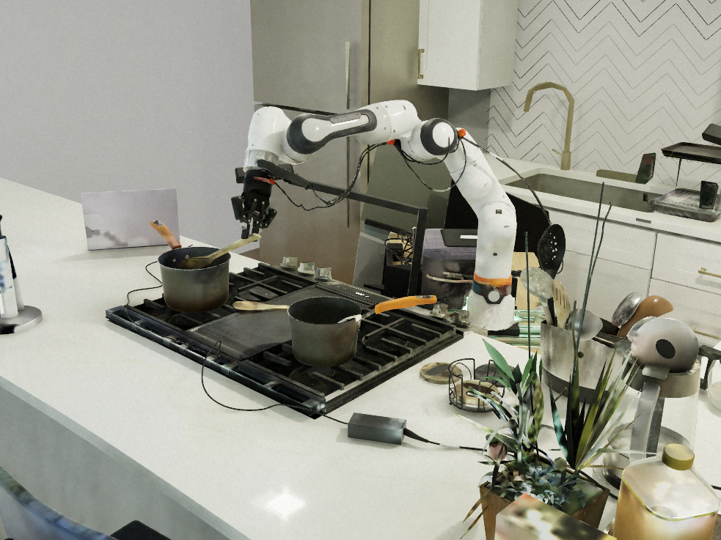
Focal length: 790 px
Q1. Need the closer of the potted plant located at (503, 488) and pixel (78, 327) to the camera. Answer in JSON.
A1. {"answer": "potted plant located at (503, 488)"}

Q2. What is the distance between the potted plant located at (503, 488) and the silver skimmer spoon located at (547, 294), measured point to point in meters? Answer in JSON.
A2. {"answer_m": 0.60}

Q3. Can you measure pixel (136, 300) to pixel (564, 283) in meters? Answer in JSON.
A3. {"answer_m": 1.91}

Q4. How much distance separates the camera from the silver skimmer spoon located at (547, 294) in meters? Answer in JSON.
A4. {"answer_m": 1.69}

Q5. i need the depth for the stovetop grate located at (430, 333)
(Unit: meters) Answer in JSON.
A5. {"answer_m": 1.99}

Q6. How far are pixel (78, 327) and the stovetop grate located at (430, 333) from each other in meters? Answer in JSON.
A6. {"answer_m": 0.92}

